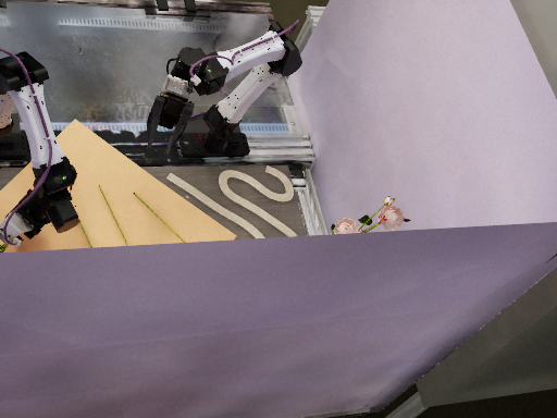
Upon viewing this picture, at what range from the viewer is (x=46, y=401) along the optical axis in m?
1.694

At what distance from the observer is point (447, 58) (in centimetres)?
201.7

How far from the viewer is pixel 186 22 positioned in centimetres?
276.8

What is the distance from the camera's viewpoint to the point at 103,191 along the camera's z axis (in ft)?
7.741

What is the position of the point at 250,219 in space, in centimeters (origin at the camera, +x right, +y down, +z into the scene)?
(-7.6, 2.8, 246.9)

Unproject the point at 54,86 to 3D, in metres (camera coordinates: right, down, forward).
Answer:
(-0.611, -0.335, 2.481)

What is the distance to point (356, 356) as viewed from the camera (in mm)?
1911

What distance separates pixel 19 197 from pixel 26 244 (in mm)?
134

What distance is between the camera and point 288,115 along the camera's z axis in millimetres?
2705

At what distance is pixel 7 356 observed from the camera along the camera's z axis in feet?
4.816

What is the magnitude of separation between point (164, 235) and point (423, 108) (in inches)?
29.15

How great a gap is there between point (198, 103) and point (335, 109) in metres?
0.401

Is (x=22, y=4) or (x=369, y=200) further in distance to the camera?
(x=22, y=4)

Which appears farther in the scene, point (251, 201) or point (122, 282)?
point (251, 201)

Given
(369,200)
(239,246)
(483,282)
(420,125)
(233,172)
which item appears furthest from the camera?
(233,172)

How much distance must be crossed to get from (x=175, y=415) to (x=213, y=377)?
218 millimetres

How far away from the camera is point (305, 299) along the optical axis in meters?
1.564

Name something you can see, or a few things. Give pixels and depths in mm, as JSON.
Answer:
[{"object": "cream wavy strip", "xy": [240, 200], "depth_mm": 2485}, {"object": "pale pink flower", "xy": [388, 219], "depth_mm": 2044}]
